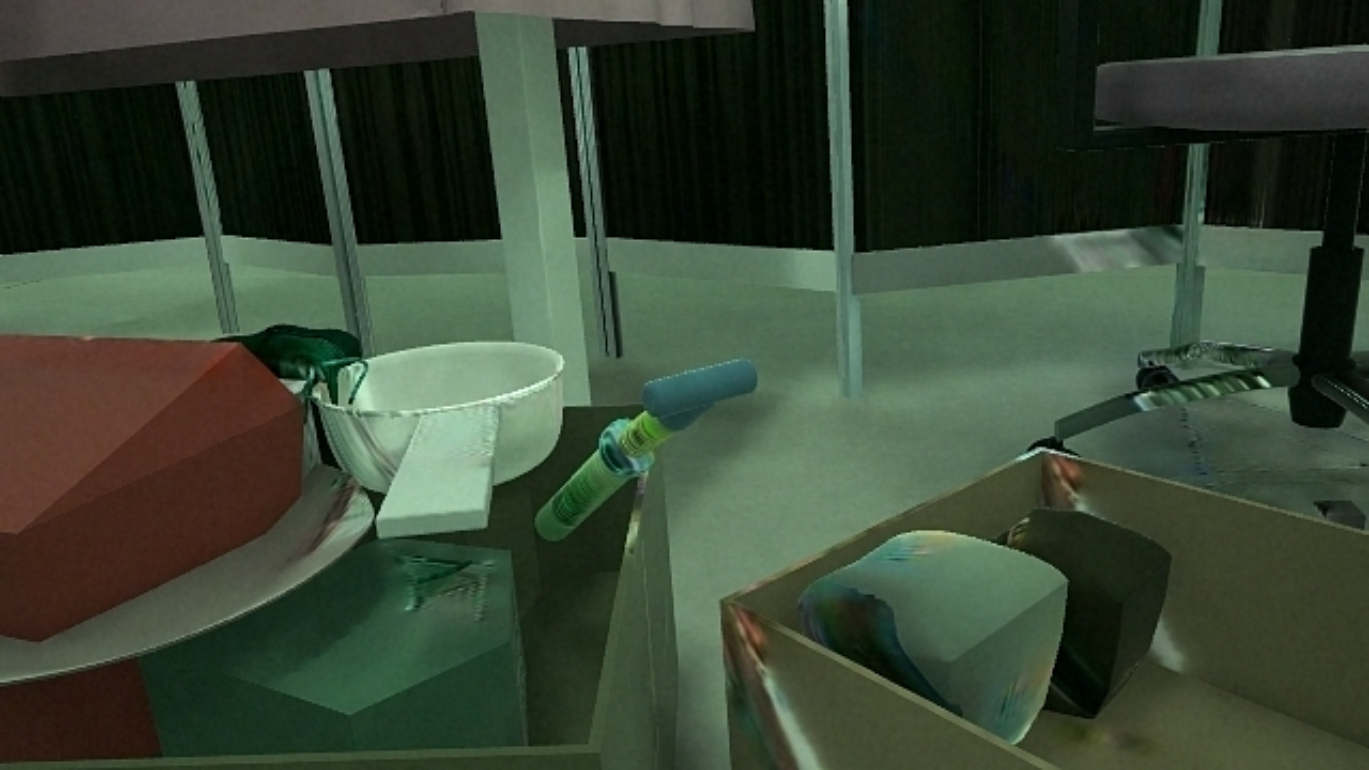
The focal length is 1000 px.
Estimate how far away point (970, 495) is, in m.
0.66
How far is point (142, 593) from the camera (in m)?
0.59
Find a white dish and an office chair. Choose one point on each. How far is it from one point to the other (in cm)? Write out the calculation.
White dish: at (311, 542), depth ≈ 62.5 cm
Office chair: at (1318, 373), depth ≈ 106.0 cm
Difference across the image ≈ 90.8 cm
Depth difference = 106.0 - 62.5 = 43.5 cm
Distance = sqrt(difference across the image^2 + depth difference^2) = sqrt(90.8^2 + 43.5^2) = 100.7 cm
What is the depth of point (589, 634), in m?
0.72
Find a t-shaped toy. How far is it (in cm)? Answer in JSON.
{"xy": [687, 401], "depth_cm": 47.5}
